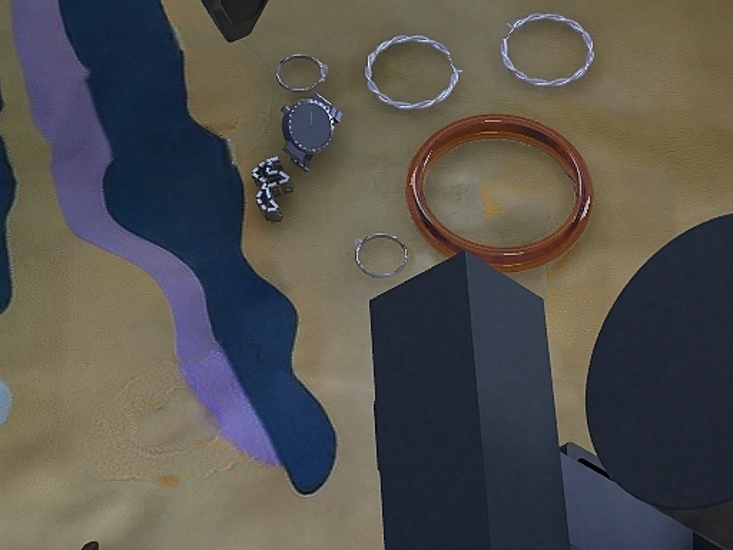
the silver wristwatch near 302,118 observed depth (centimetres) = 100.6
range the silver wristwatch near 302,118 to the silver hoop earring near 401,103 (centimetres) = 4.8
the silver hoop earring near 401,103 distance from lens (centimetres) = 103.1
